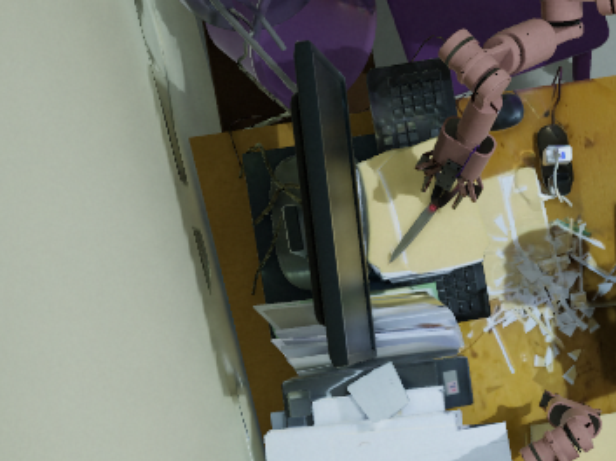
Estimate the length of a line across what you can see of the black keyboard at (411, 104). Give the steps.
Physical size: about 14.8 cm
Opposite edges: (371, 111), (455, 97)
Size in the image = sqrt((455 - 371)^2 + (111 - 97)^2) = 85 px
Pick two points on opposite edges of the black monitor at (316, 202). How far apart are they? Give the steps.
Physical size: about 46.7 cm
Opposite edges: (297, 42), (336, 366)
Size in the image = sqrt((336 - 297)^2 + (366 - 42)^2) = 326 px
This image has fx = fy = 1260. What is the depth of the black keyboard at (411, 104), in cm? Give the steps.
Distance from the camera = focal length * physical size / size in the image = 1260 * 14.8 / 85 = 219.4 cm
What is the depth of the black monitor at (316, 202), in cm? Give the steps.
Distance from the camera = focal length * physical size / size in the image = 1260 * 46.7 / 326 = 180.5 cm
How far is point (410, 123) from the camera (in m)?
2.200
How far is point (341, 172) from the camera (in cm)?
197.7
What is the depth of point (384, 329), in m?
2.137
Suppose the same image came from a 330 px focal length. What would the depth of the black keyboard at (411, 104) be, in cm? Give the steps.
Distance from the camera = focal length * physical size / size in the image = 330 * 14.8 / 85 = 57.5 cm
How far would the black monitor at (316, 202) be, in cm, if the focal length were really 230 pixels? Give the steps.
Distance from the camera = focal length * physical size / size in the image = 230 * 46.7 / 326 = 32.9 cm
